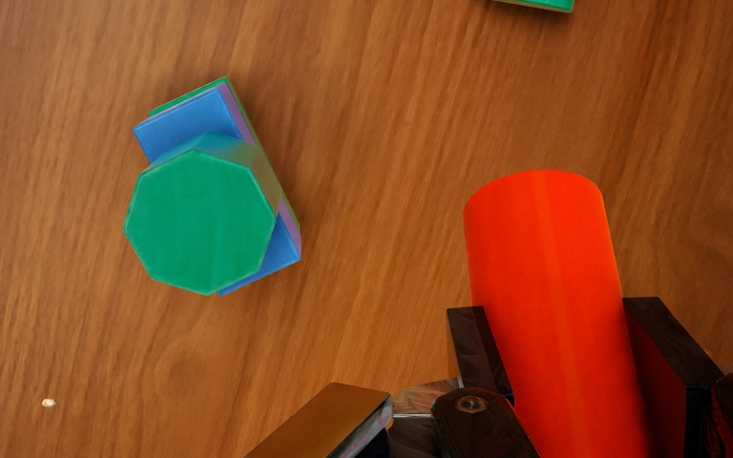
In this picture, how far from the camera is the green octagonal block near (225,202)?
Maybe 22.5 centimetres.
What's the z-distance of the spot at pixel (1,237) from the camera?
Roughly 30.8 centimetres from the viewpoint.
How far are the green octagonal block near (225,202) and the spot at pixel (634,405) from each other?
Around 11.9 centimetres, point to point.
For this photo, is the spot at pixel (136,236) or the spot at pixel (447,384) closer to the camera?
The spot at pixel (447,384), I think.
47 centimetres: is the spot at pixel (95,349) farther than that from the camera?
no
Tell me the distance from the camera to the spot at pixel (669,419).
Roughly 14.0 centimetres.
